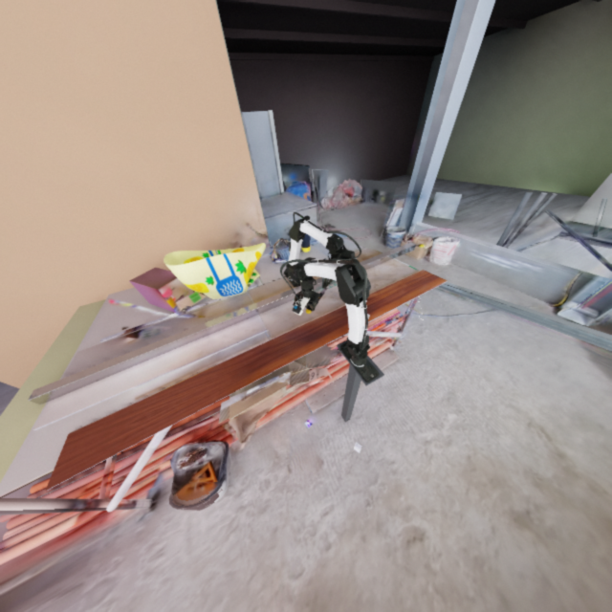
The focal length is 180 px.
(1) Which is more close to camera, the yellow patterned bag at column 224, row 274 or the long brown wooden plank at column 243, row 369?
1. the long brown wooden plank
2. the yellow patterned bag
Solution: 1
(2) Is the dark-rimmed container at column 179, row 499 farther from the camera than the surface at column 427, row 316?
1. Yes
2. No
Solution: 2
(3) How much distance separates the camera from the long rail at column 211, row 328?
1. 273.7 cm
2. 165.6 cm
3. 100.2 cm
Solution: 3
